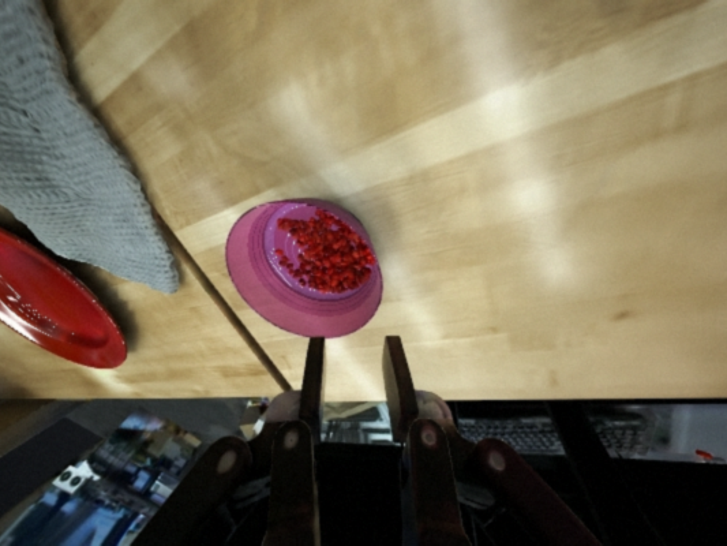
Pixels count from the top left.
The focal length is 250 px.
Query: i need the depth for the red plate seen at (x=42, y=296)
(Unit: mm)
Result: about 318 mm
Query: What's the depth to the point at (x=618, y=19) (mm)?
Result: about 128 mm
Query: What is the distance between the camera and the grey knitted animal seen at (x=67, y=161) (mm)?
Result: about 187 mm
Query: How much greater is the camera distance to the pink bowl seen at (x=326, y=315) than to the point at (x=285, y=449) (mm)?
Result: about 154 mm
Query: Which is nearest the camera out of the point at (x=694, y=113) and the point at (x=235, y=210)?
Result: the point at (x=694, y=113)
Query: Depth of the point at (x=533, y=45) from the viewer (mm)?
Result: about 136 mm
